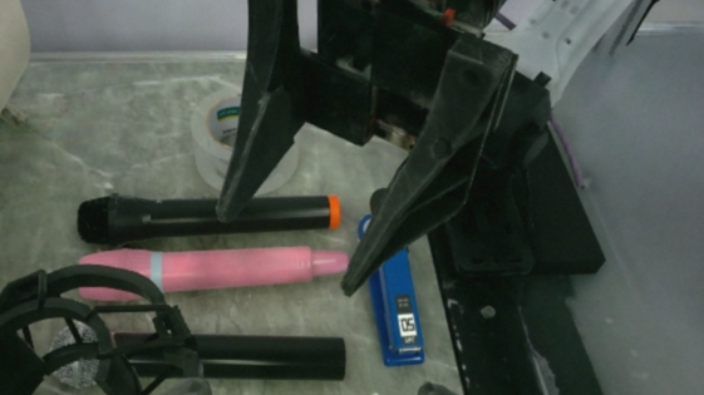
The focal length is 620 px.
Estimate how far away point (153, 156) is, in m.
0.66
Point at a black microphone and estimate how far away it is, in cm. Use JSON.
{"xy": [320, 213], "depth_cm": 58.5}
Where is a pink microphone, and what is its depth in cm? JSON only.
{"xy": [277, 271], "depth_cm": 54.6}
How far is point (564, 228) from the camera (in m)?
0.59
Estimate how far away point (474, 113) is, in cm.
24.5
